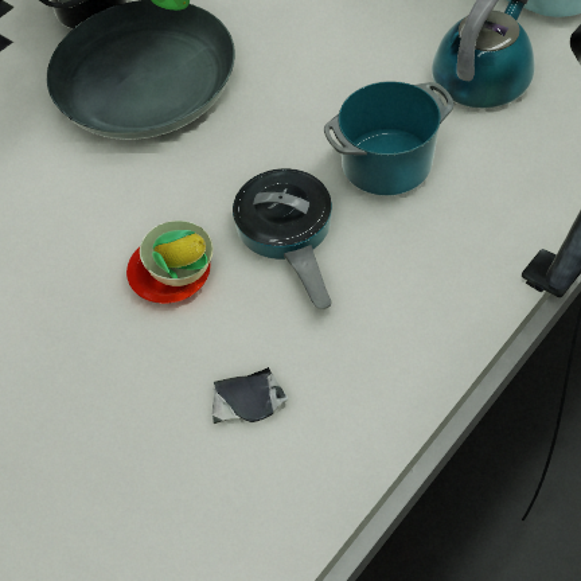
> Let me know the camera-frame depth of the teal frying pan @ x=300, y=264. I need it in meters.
1.035 m
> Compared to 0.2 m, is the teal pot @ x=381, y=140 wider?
no
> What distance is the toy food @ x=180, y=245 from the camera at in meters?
1.019 m
